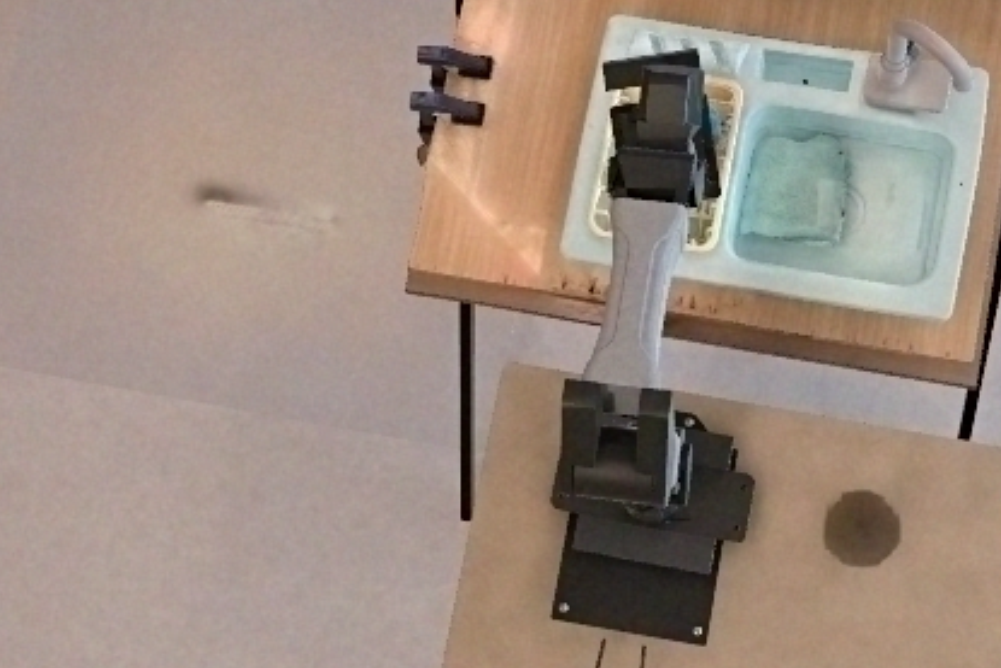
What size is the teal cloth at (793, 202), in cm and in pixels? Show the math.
True size ≈ 10.4 cm
Edge pixels: (787, 241), (805, 142)
Size in the image = √((805 - 787)² + (241 - 142)²) = 101 px
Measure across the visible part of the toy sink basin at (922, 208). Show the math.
True size ≈ 26.1 cm
Edge pixels: (756, 291), (795, 41)
Size in the image = √((795 - 756)² + (291 - 41)²) = 253 px
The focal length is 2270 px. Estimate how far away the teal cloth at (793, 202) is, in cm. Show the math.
Distance = focal length × true size / size in the image = 2270 × 10.4 / 101 = 233.7 cm
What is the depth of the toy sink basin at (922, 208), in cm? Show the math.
Distance = focal length × true size / size in the image = 2270 × 26.1 / 253 = 234.2 cm
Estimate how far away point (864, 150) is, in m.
2.31
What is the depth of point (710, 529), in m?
2.27
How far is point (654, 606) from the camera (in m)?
2.27
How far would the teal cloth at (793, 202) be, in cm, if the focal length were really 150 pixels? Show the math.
Distance = focal length × true size / size in the image = 150 × 10.4 / 101 = 15.4 cm
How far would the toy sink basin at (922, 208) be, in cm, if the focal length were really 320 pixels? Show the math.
Distance = focal length × true size / size in the image = 320 × 26.1 / 253 = 33.0 cm
